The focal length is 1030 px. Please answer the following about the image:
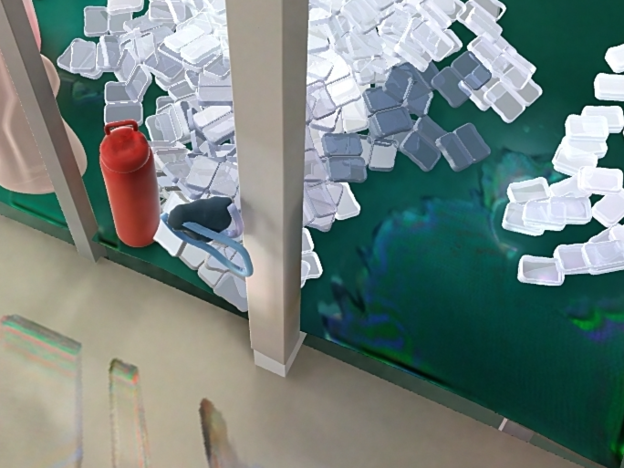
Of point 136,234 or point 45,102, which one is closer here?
point 45,102

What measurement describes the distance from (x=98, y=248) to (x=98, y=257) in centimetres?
1.9

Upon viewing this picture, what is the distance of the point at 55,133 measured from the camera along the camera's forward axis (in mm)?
1220

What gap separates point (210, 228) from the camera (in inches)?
41.58

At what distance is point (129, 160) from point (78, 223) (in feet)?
0.611

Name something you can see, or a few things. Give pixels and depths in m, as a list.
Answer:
- red cylinder [130, 182]: 1.286 m

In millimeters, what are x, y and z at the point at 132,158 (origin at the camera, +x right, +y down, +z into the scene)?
(-221, -93, 1260)

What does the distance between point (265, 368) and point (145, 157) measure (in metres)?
0.345

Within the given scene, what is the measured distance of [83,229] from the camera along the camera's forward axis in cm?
141.0

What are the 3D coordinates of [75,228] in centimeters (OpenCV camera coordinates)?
(-32.9, -0.8, 142.1)

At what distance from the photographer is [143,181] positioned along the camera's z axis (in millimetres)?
1298

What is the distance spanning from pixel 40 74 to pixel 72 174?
0.665ft

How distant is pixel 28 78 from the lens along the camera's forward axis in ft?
3.653

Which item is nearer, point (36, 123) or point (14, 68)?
point (14, 68)

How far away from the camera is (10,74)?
1126 mm

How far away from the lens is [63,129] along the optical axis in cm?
123.5

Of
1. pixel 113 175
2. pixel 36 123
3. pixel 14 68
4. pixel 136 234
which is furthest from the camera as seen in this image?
pixel 136 234

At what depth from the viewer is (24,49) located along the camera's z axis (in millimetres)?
1080
